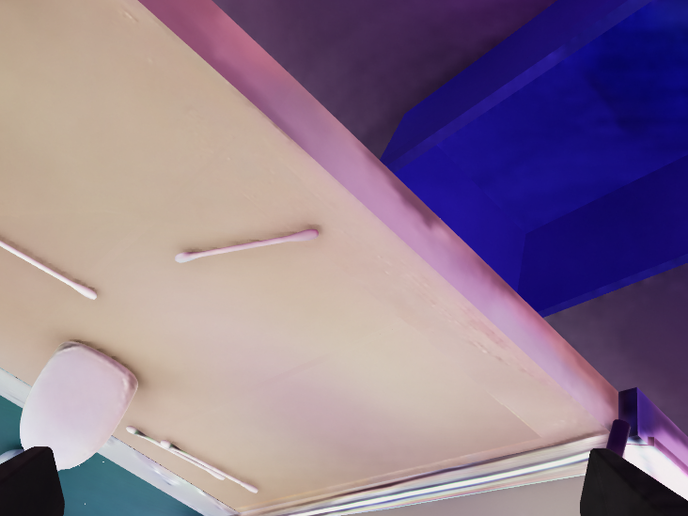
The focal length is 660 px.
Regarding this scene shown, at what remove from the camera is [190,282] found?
29.6cm

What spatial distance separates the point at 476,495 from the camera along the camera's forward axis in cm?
32.4

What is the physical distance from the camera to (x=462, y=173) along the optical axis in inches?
46.64

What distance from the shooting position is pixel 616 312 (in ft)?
4.383

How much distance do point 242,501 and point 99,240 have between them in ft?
0.836

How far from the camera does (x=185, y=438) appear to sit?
1.376 feet

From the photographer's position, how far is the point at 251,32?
43.92 inches

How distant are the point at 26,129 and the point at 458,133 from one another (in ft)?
3.115

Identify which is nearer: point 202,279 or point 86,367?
point 202,279

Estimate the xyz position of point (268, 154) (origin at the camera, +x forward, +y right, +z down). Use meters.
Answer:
(0.228, -0.026, -0.036)

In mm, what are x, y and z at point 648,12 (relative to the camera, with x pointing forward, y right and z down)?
(899, 423, -342)

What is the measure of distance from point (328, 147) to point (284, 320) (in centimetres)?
9.6

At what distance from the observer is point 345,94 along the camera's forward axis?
1.149 metres

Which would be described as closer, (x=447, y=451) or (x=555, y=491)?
(x=555, y=491)

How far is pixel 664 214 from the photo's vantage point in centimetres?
99.6

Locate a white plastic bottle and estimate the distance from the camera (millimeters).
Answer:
(72, 389), 348 millimeters

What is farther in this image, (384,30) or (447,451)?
(384,30)

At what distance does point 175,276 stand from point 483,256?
35.37 inches
